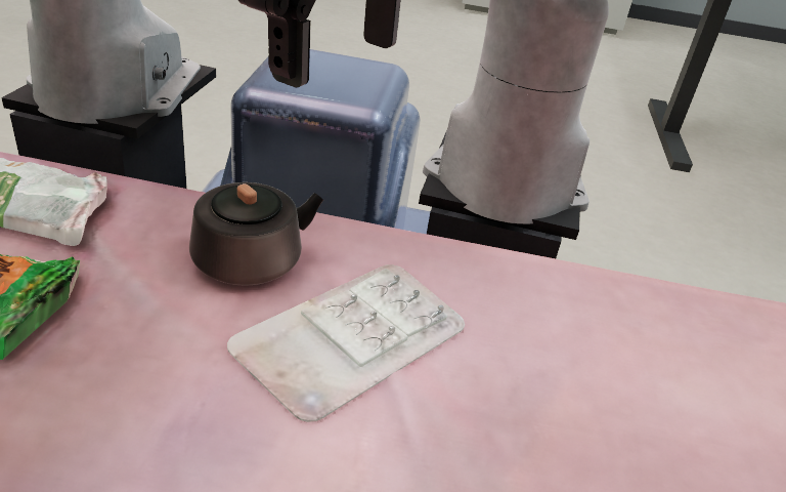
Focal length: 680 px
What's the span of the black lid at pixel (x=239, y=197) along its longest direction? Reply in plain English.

That's around 2.4 inches.

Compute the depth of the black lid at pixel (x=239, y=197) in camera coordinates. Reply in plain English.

Depth: 23.0 inches.

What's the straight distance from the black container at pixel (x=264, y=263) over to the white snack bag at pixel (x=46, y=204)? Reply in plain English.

Close to 8.4 inches.

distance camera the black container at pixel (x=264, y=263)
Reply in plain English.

Roughly 22.6 inches from the viewpoint.

